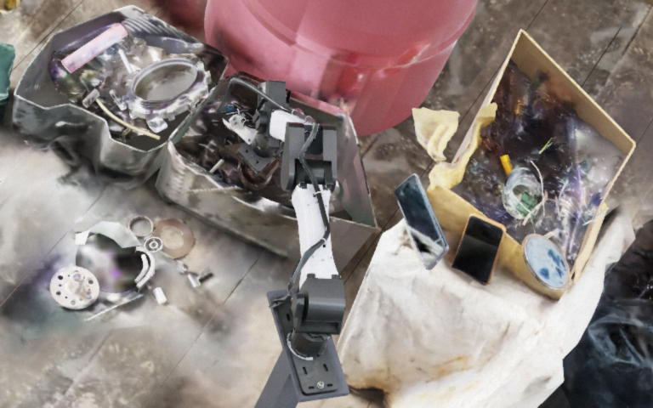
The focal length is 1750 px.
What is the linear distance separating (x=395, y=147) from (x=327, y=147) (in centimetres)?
86.8

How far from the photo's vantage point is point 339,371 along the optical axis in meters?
3.144

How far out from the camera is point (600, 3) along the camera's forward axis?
14.722 ft

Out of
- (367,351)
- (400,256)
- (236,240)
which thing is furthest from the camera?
(236,240)

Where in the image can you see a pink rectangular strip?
(85,53)

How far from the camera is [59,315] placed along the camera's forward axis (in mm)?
3577

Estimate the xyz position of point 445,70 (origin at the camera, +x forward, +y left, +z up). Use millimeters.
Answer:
(4223, -286, 323)

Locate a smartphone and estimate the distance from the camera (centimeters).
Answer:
[413, 205], 337.3 centimeters

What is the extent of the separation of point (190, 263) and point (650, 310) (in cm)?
96.6

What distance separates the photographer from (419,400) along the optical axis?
3.557 m

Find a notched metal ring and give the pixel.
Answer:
(178, 95)

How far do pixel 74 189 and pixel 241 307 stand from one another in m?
0.444

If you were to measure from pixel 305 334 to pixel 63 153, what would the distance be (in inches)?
37.51

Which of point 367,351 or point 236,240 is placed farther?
point 236,240

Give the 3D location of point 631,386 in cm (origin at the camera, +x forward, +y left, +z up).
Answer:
(346.1, -60.3, -36.1)

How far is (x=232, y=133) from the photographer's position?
374.6 cm

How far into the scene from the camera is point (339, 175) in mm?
3751

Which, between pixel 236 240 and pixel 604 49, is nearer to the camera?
pixel 236 240

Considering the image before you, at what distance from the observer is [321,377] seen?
3.116 meters

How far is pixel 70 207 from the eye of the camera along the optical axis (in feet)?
12.231
